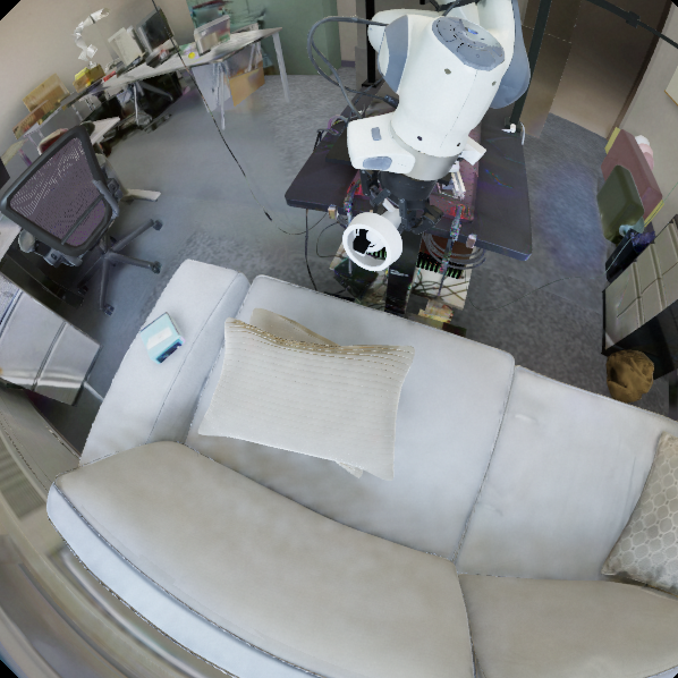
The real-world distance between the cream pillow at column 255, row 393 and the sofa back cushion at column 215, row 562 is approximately 33.7 cm.
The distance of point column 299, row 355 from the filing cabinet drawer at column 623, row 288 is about 160.5 cm.
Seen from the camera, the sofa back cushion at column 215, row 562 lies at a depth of 45.0 cm.
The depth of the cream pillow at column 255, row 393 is 61.6 cm.
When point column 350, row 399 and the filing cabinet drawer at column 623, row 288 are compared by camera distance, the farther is the filing cabinet drawer at column 623, row 288.
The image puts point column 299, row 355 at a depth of 62.5 cm.
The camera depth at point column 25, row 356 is 97.6 cm.
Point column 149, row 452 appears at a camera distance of 69.9 cm.
